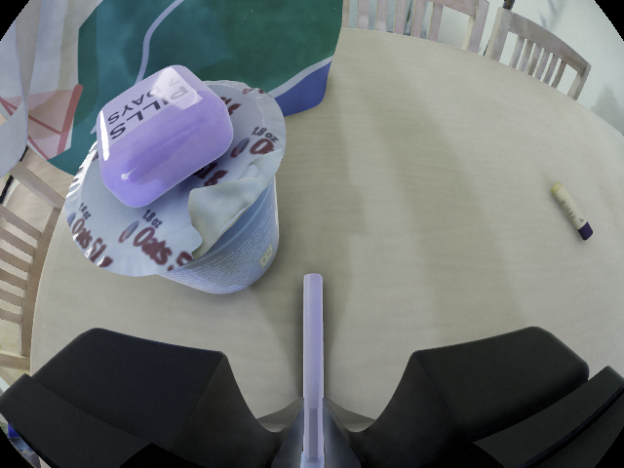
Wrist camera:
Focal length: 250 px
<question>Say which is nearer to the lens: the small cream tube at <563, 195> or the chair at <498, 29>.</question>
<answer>the small cream tube</answer>
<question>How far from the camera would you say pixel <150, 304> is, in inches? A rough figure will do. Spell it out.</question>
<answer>five inches</answer>
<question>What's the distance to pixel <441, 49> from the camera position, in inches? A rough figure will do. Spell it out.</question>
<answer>twelve inches</answer>
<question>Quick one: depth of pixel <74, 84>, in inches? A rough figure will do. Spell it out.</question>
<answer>three inches</answer>
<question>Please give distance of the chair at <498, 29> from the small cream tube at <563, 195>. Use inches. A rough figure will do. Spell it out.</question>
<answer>twenty-two inches</answer>
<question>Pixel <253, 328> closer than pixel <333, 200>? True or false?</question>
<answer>true</answer>
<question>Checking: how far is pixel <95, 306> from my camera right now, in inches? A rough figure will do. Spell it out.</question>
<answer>five inches</answer>
